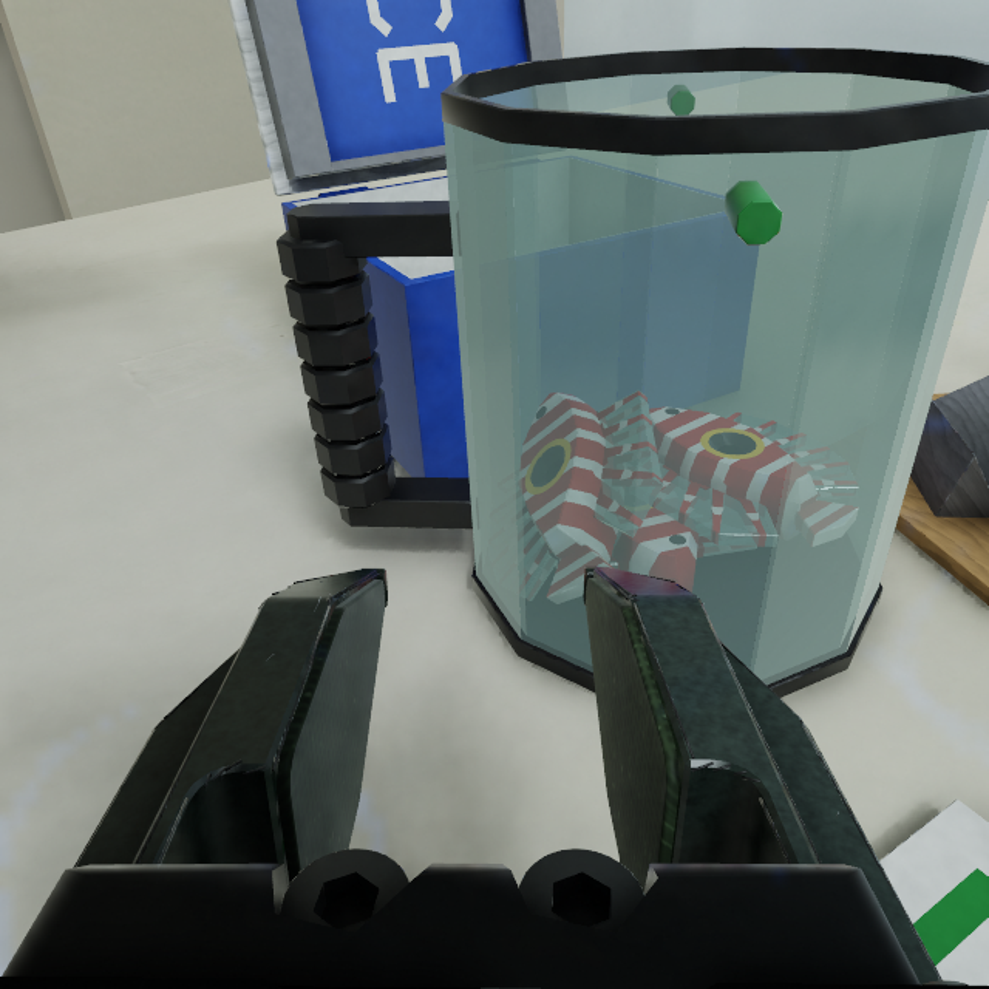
### Which way is the transparent cylindrical container from the fingertips, left or right, and how far? In centimeters, please.
right by 2.8 cm

### Which way is pixel <428, 693> from the fingertips, left or right, and how far? In centimeters, please.
left by 1.4 cm

### Which way is pixel <529, 714> from the fingertips, left or right, and how far? In centimeters, please.
right by 0.9 cm

### Which way is pixel <986, 774> from the fingertips, left or right, and how far? In centimeters, please.
right by 10.0 cm

### Along the approach axis only, how far from the fingertips to the transparent cylindrical container? In centimeters, please.
approx. 3.1 cm

### what's the forward distance to pixel <529, 714> from the fingertips along the tool axis
In centimeters, please.
approx. 4.3 cm

### Based on the hand-eye camera, up or down to aim at the transparent cylindrical container?
up

